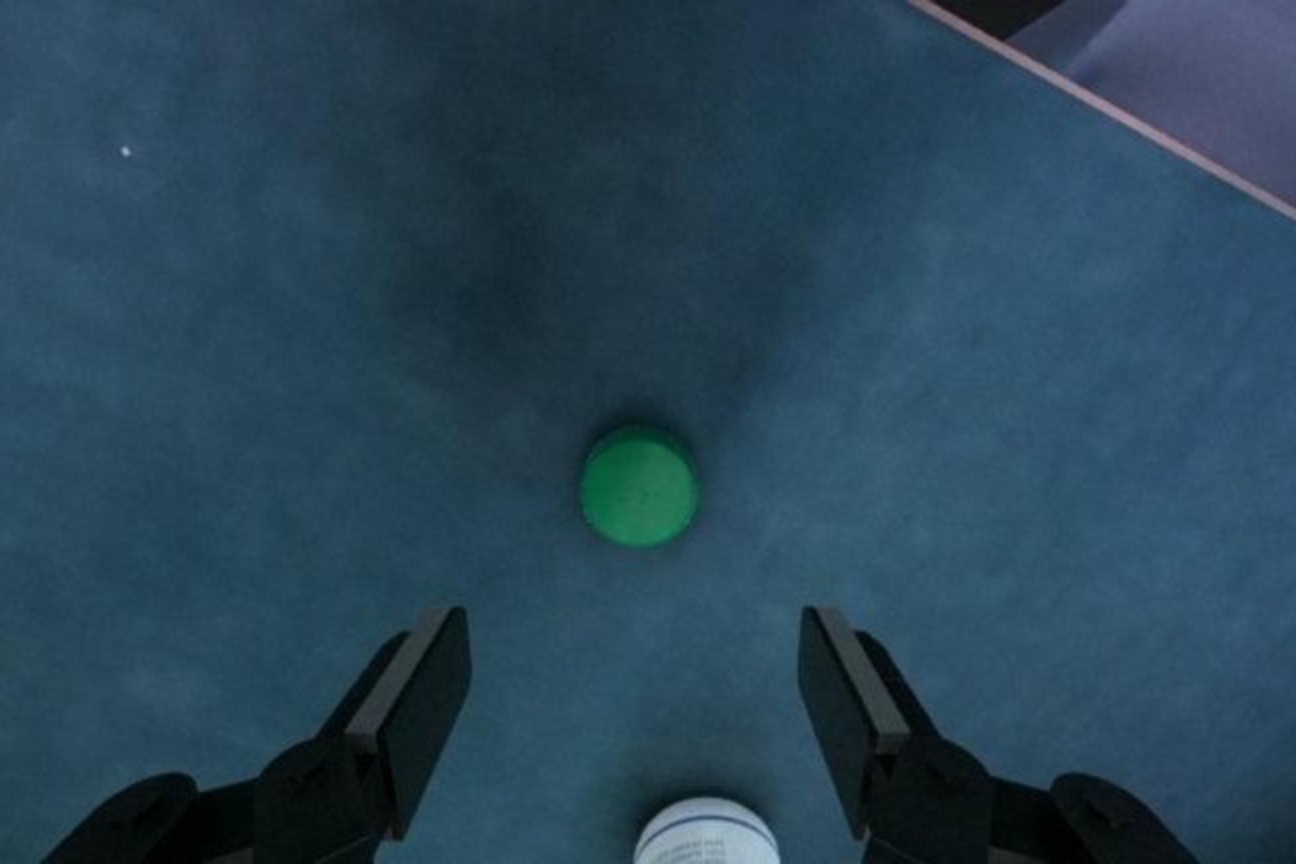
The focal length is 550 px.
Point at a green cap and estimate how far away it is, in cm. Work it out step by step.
Pixel: (663, 495)
Edge pixels: (639, 426), (639, 546)
Apparent size = 546 - 426 = 120 px
Physical size ≈ 4.3 cm
Distance = focal length * physical size / apparent size = 550 * 4.3 / 120 = 19.7 cm
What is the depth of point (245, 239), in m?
0.184
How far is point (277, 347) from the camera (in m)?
0.194
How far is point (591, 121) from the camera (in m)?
0.174
